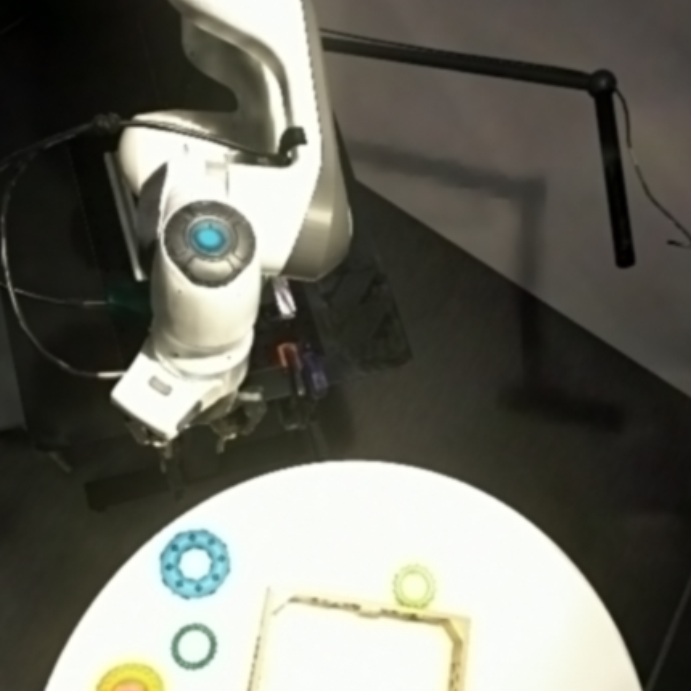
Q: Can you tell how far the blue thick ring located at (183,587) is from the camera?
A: 118 centimetres, roughly.
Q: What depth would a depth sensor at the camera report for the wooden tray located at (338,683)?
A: 120 centimetres.
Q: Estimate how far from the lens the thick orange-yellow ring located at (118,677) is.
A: Somewhere near 113 centimetres.
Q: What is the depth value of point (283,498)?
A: Somewhere near 128 centimetres.
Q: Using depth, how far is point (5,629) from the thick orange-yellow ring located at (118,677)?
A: I'd say 114 centimetres.
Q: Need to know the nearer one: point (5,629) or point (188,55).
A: Point (188,55), it seems.
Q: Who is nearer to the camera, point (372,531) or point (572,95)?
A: Pretty sure it's point (372,531).
